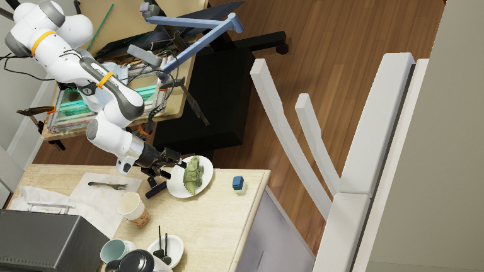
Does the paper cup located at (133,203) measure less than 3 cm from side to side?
No
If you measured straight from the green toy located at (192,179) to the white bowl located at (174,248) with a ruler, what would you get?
25 cm
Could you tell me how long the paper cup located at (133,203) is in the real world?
13 cm
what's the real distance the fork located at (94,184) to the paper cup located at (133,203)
27 cm
